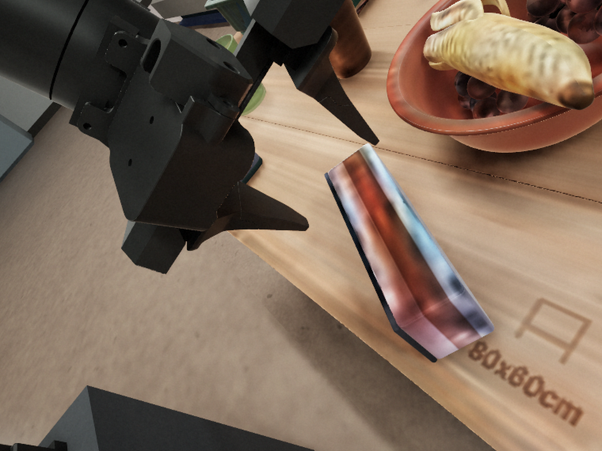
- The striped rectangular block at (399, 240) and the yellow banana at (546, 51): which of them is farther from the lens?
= striped rectangular block
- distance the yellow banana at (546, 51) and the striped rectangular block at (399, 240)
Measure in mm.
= 112
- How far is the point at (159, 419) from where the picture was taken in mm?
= 474
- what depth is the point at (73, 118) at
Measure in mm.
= 172
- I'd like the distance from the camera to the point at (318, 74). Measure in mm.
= 184
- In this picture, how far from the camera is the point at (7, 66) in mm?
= 159
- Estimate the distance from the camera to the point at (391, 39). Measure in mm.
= 437
